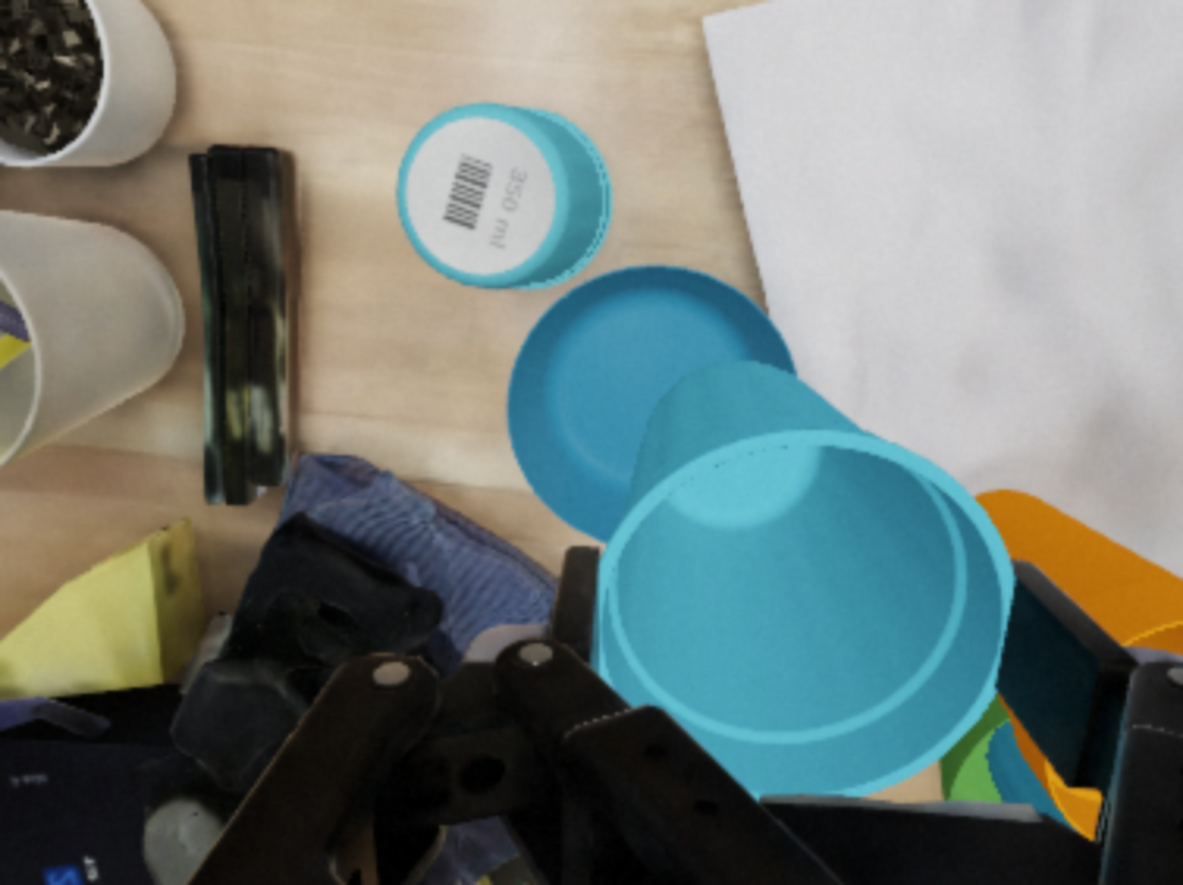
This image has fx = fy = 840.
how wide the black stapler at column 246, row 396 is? 4.0 cm
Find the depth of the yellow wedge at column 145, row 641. 39.0 cm
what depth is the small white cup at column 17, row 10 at 32.0 cm
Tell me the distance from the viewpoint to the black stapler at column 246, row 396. 37.3 cm
